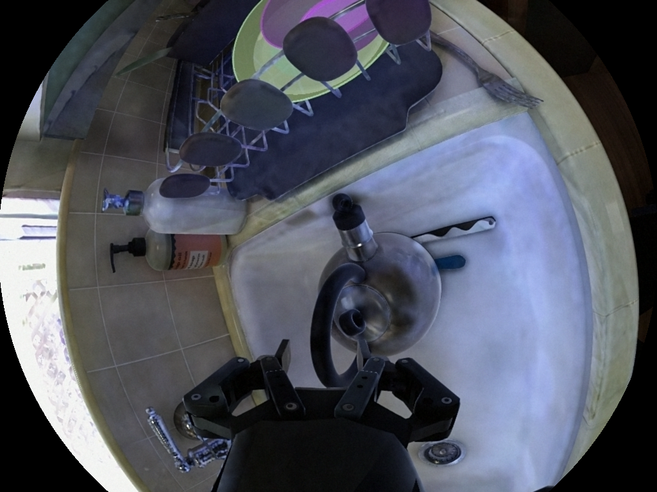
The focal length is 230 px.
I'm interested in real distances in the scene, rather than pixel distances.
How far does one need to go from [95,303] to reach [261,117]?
0.308 metres

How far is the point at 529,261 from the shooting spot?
0.231 metres

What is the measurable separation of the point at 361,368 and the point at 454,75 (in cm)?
29.6

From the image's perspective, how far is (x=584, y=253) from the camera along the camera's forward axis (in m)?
0.123

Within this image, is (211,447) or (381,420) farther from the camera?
(211,447)

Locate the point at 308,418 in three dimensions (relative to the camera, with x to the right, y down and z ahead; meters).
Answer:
(-0.009, 0.078, 0.082)

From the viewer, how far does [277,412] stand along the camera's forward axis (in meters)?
0.086

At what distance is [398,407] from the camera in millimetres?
375

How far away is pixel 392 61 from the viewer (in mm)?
181

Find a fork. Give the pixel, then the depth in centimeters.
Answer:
[501, 91], 13.9 centimeters

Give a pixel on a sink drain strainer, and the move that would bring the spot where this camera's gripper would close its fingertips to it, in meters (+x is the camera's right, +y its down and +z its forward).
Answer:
[437,455], offset (0.268, 0.418, 0.151)

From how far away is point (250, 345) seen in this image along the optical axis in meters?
0.351

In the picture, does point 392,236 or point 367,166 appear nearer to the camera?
point 367,166

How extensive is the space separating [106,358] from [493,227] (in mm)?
584

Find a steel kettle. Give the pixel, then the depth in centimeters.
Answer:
(375, 261), 27.0 centimeters

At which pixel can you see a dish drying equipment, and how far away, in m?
[296,149], 0.241 m

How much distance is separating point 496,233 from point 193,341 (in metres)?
0.507

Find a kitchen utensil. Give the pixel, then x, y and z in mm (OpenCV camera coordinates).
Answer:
[457, 230], at (204, -25, 321)

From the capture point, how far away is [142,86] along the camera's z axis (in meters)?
0.288

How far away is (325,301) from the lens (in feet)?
0.630

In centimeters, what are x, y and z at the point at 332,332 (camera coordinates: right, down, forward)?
(0.6, 12.0, 30.0)

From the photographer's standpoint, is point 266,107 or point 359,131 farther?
point 359,131
